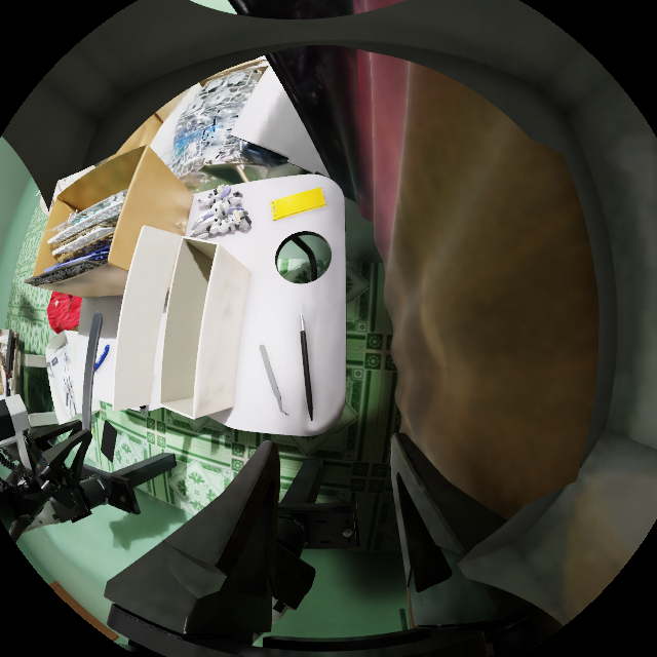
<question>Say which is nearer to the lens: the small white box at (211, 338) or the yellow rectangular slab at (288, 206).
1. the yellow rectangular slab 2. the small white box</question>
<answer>2</answer>
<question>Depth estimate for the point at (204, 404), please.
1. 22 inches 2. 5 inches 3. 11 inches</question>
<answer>3</answer>
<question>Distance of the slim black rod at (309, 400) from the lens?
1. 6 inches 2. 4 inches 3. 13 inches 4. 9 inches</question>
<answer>3</answer>
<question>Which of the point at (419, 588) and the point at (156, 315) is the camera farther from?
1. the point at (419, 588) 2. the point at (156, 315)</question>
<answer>2</answer>
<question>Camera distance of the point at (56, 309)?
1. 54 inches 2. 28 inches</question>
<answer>2</answer>
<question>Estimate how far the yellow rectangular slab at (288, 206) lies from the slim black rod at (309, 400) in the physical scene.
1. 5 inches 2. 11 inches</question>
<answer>2</answer>
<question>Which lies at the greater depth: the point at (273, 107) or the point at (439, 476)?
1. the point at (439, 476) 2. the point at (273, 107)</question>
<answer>2</answer>
